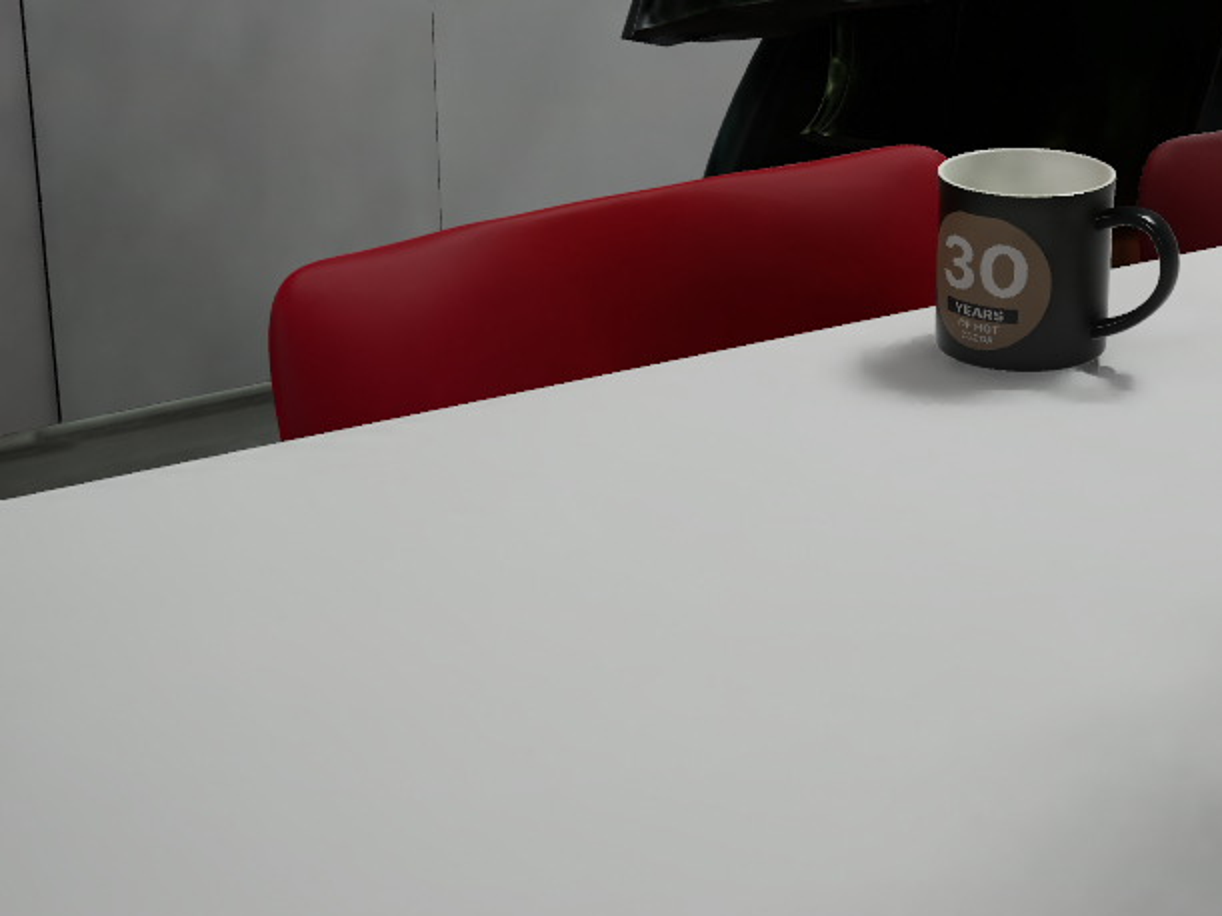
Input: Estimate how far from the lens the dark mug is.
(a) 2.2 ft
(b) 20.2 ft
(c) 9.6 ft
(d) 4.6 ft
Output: d
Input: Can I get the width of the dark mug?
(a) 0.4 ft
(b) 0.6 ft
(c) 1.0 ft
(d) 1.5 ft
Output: a
